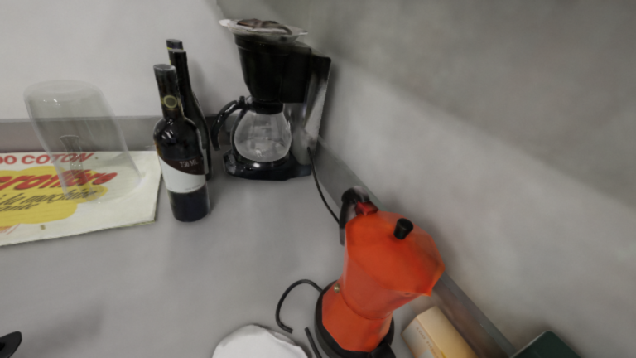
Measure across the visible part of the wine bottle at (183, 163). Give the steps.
Real span ~ 29.8 cm
Edge pixels: (157, 63), (198, 220)
Span in pixels = sqrt((198 - 157)**2 + (220 - 63)**2) = 162 px
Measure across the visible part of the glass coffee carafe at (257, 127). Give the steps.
Real span ~ 19.4 cm
Edge pixels: (212, 122), (290, 132)
Span in pixels = sqrt((290 - 212)**2 + (132 - 122)**2) = 79 px
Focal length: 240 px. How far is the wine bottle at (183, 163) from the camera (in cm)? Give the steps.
Depth = focal length * real span / span in pixels = 240 * 29.8 / 162 = 44.1 cm
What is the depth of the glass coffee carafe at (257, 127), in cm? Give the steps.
Depth = focal length * real span / span in pixels = 240 * 19.4 / 79 = 58.9 cm
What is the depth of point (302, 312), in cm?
40.6
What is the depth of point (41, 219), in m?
0.452
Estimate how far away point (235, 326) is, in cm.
37.4
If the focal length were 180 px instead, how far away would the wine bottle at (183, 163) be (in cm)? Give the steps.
Depth = focal length * real span / span in pixels = 180 * 29.8 / 162 = 33.1 cm
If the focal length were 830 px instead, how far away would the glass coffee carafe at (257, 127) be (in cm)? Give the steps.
Depth = focal length * real span / span in pixels = 830 * 19.4 / 79 = 203.8 cm
